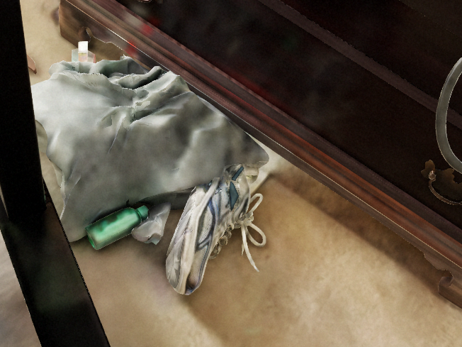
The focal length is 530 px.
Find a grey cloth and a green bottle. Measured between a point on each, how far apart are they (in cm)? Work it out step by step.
Grey cloth: pixel (175, 134), depth ≈ 81.2 cm
Green bottle: pixel (118, 230), depth ≈ 83.1 cm
Offset across the image ≈ 17.3 cm
Depth offset = 83.1 - 81.2 = 1.9 cm
Straight-line distance = sqrt(offset across the image^2 + depth offset^2) = sqrt(17.3^2 + 1.9^2) = 17.4 cm
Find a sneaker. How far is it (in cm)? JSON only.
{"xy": [218, 205], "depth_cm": 81.1}
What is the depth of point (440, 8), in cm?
47.7
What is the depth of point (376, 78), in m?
0.721
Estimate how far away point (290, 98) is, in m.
0.835
